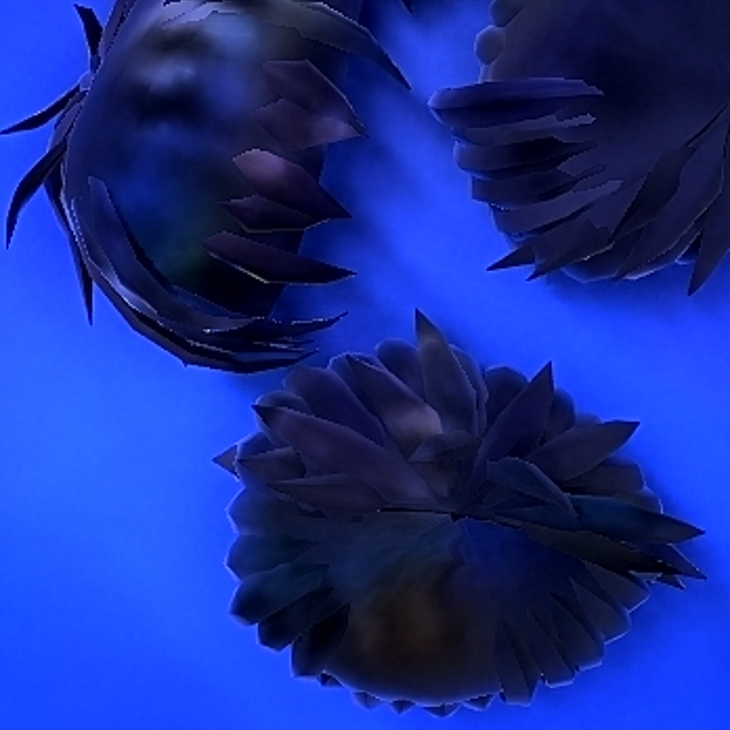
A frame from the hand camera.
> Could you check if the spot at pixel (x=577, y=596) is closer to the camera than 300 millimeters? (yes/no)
Yes.
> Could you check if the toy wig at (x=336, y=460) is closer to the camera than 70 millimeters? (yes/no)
No.
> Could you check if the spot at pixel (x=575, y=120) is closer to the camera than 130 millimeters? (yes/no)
No.
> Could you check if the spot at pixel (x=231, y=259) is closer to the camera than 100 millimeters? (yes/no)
No.
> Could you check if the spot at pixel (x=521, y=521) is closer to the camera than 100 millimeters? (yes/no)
No.
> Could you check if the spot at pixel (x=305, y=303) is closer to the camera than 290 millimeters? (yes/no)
Yes.
